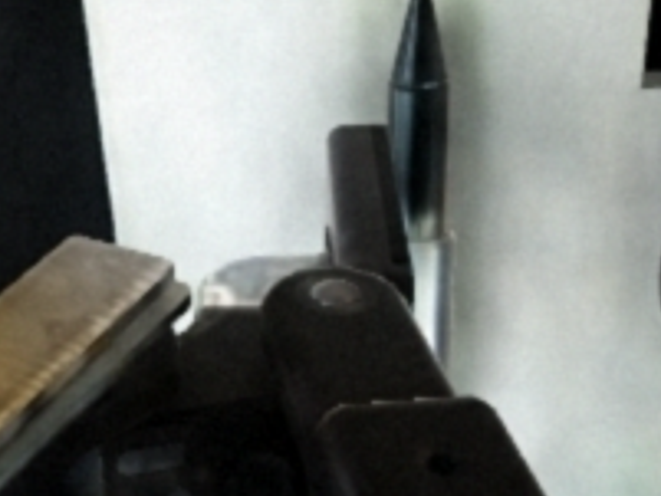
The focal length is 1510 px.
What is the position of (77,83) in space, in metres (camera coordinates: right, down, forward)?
(-0.032, -0.021, 0.189)

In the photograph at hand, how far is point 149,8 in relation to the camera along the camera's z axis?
173 mm

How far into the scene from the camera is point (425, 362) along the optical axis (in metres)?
0.114

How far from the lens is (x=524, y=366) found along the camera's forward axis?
0.645 feet

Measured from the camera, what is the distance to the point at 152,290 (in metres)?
0.116

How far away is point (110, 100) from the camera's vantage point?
6.99 inches

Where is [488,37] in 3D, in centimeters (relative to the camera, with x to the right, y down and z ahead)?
(1.8, -2.5, 17.8)

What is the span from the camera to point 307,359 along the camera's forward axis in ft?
0.373

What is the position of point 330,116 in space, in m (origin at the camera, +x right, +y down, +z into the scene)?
(0.000, -0.016, 0.181)

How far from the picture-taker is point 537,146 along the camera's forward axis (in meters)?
0.184

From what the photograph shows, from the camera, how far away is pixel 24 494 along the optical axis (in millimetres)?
103

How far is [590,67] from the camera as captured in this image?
18.0 centimetres
